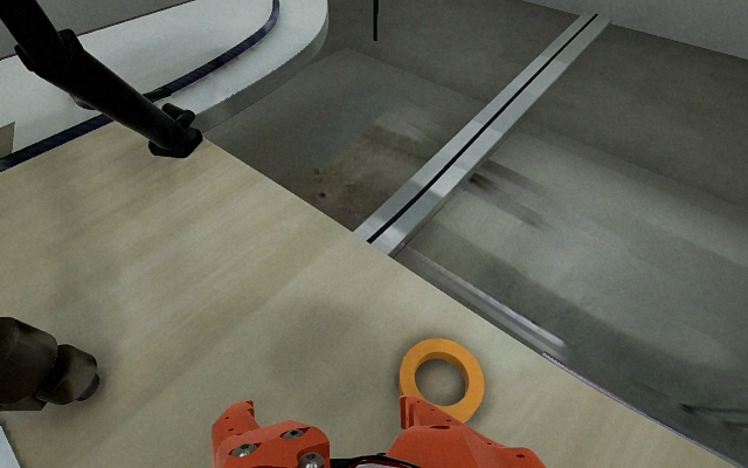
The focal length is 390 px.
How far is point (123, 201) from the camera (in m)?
0.287
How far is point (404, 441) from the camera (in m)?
0.076
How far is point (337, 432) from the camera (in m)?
0.185
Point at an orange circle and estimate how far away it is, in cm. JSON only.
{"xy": [462, 360], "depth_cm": 19.8}
